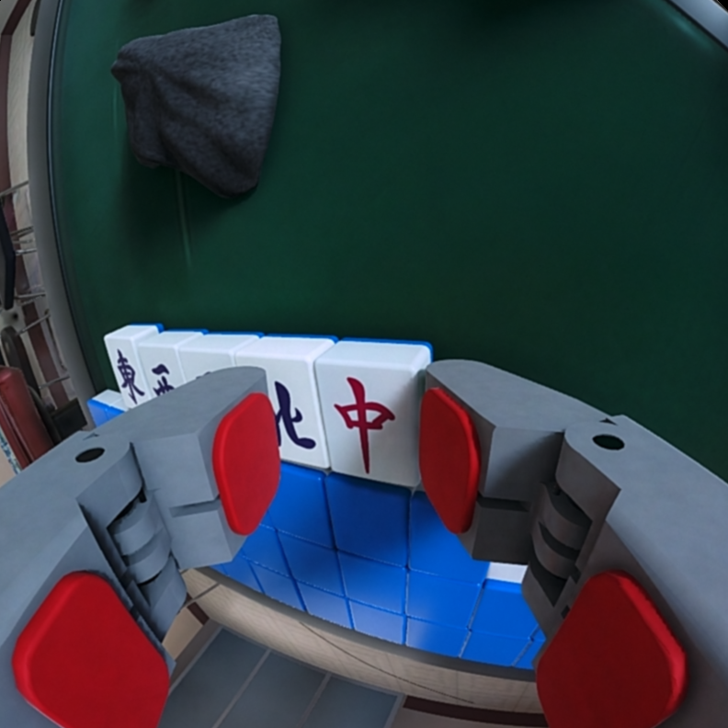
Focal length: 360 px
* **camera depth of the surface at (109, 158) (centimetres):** 14.1
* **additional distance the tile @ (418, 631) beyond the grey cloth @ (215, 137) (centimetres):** 5.9
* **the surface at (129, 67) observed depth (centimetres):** 7.4
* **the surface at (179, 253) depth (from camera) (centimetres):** 14.6
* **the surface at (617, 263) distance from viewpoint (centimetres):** 8.4
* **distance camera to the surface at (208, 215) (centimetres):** 13.2
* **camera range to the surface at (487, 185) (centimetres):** 9.2
